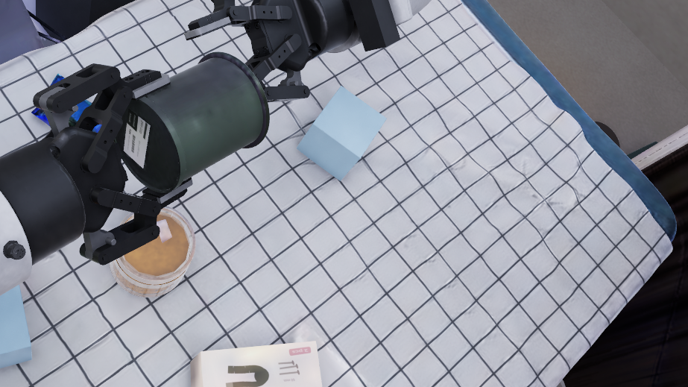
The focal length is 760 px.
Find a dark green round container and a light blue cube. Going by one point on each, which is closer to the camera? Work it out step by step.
Dark green round container: at (201, 133), depth ≈ 58.7 cm
Light blue cube: at (352, 129), depth ≈ 92.0 cm
Compare the depths: 58.7 < 92.0
Closer to the camera: dark green round container
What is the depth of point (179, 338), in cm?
82.1
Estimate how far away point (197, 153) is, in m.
0.588
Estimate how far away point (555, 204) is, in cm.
105.4
